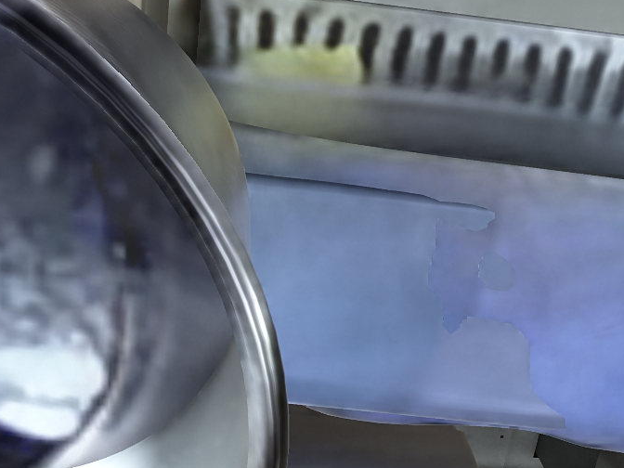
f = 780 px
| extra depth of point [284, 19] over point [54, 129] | 3.2 inches |
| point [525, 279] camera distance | 9.6 inches |
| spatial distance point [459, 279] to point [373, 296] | 1.0 inches |
